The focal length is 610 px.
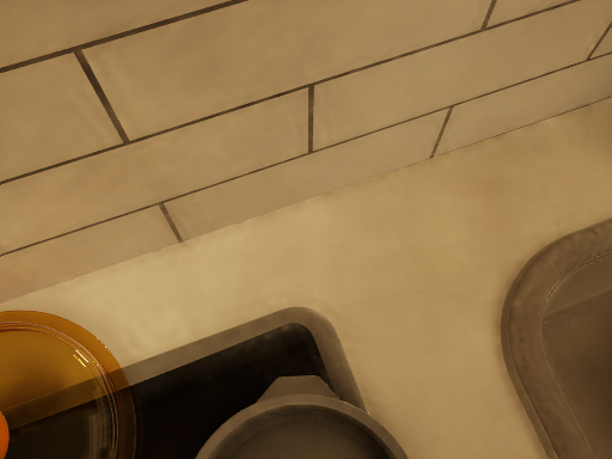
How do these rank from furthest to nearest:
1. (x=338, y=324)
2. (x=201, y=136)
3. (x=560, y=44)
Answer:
1. (x=338, y=324)
2. (x=560, y=44)
3. (x=201, y=136)

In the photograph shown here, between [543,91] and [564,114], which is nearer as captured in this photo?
[543,91]

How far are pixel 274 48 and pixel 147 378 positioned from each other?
117 mm

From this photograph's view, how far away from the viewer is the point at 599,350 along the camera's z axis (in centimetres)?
27.0

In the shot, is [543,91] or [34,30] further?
[543,91]

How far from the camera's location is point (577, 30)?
0.609 feet

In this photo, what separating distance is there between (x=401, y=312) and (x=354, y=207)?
4.3 centimetres

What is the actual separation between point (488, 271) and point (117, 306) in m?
0.131

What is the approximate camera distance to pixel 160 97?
0.470 ft

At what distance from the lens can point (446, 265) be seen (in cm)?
21.9

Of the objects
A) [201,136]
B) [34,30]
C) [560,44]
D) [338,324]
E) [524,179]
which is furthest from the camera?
[524,179]

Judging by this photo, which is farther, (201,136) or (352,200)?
(352,200)

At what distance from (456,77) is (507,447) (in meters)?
0.118

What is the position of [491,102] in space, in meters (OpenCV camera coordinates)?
(0.064, -0.044, 0.210)

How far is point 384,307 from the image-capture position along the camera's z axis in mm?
213

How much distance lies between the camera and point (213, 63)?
0.139 m

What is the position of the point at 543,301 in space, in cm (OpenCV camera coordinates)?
(8.1, 2.5, 20.9)

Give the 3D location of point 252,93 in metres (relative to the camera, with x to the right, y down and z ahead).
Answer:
(-0.013, -0.034, 0.155)

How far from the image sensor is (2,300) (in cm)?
21.3

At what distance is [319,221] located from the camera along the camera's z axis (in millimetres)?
225

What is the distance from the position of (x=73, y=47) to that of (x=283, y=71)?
0.051 metres

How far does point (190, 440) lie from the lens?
0.194 metres

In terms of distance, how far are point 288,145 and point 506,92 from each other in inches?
3.09
